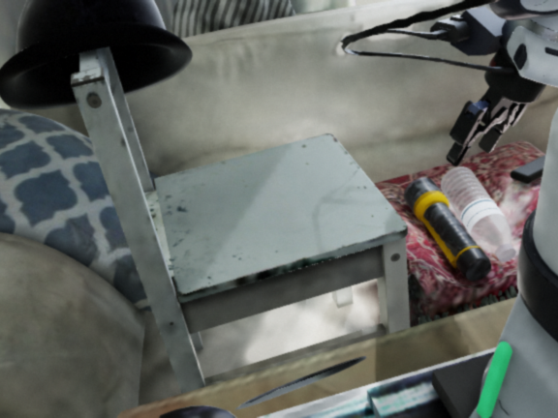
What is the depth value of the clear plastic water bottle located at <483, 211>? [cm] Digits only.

101.8

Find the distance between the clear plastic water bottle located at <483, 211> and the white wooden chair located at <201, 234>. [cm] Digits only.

50.6

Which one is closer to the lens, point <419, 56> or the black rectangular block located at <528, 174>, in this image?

point <419, 56>

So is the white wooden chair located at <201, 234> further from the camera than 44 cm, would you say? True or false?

true

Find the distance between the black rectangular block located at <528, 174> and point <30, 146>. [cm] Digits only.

82.8

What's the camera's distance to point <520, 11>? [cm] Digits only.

66.4

